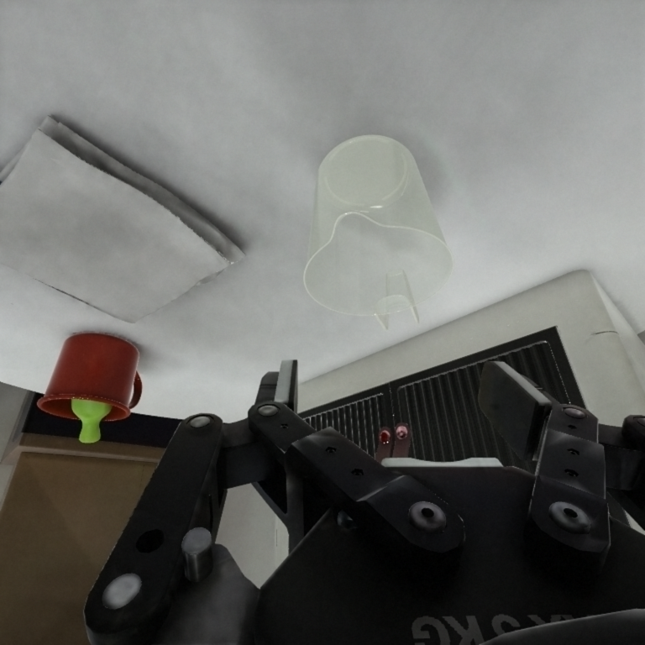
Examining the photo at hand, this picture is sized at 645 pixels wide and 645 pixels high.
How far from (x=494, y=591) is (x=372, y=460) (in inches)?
1.21

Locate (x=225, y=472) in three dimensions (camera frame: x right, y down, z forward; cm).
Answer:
(-2.7, 4.2, 10.5)

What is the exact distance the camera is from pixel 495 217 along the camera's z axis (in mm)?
291

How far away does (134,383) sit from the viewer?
0.497m

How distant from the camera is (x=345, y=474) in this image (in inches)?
3.15

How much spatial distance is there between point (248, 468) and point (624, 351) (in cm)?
34.1

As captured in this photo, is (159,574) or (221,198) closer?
(159,574)

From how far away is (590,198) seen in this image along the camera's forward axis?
277mm

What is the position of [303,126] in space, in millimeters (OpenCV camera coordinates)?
(-11, -115, 222)

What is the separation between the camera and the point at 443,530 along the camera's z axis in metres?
0.064

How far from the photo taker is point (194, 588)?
0.222ft

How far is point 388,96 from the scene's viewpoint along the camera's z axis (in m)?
0.208

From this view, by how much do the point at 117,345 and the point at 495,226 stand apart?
0.410 meters

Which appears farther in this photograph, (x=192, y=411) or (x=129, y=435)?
(x=129, y=435)

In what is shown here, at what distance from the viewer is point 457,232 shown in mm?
305

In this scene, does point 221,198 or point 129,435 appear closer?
point 221,198

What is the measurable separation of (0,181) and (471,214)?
1.063 feet

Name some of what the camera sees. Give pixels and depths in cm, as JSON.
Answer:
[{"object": "red mug", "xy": [79, 367], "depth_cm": 40.6}, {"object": "folded towel", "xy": [70, 243], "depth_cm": 27.6}, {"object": "clear jug", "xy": [361, 247], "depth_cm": 26.7}]
